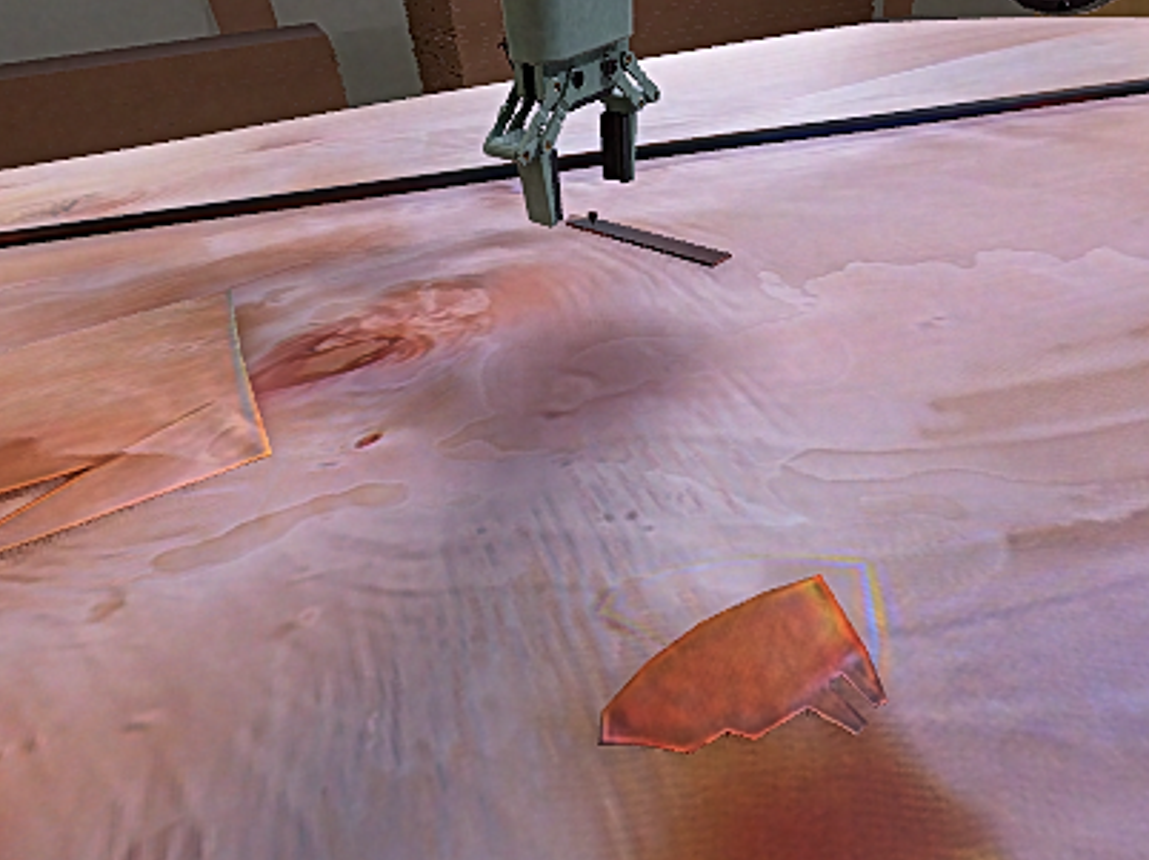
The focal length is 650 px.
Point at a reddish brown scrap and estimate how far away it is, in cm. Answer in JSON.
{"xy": [684, 707], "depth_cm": 21.9}
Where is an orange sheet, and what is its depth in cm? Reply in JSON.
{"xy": [190, 407], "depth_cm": 36.5}
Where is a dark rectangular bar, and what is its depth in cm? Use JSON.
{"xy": [615, 232], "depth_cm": 52.3}
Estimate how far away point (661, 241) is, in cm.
49.9
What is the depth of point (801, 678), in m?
0.225
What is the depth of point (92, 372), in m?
0.406
